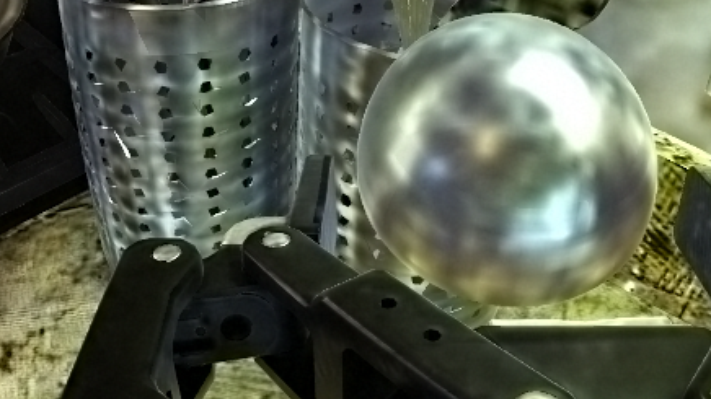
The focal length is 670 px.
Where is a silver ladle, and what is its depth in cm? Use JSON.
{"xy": [529, 140], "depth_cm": 15.0}
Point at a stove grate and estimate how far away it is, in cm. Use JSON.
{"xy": [8, 184], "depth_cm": 37.9}
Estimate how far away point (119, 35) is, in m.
0.257
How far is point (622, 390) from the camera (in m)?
0.083
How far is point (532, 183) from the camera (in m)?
0.149
